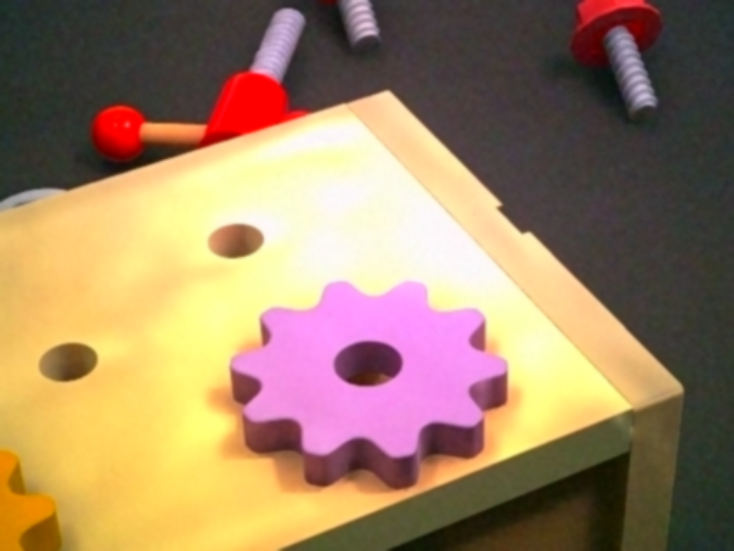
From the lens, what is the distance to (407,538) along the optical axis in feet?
1.173

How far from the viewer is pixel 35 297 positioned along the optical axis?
40.2 cm

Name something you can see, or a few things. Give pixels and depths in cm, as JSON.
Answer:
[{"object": "purple gear", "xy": [294, 403], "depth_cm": 35.9}, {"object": "red screw", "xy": [611, 43], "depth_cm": 68.0}]

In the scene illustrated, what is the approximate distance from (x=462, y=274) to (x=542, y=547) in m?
0.060

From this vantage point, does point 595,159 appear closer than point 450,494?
No

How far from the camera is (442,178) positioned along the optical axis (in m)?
0.430

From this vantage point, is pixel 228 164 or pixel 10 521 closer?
pixel 10 521

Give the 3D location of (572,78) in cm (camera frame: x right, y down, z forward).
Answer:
(7.6, -7.3, 69.7)

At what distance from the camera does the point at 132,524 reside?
34.8cm

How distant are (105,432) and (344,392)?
48mm

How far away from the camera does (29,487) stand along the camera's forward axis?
0.357m

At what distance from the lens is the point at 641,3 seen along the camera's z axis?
2.212 feet

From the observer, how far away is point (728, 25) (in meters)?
0.722

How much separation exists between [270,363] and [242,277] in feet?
0.132

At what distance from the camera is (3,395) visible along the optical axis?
37.8cm

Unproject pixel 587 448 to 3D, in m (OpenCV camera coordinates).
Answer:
(0.043, 0.034, 0.368)

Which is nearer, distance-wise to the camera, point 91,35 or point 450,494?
point 450,494

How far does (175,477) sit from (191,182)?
0.096 m
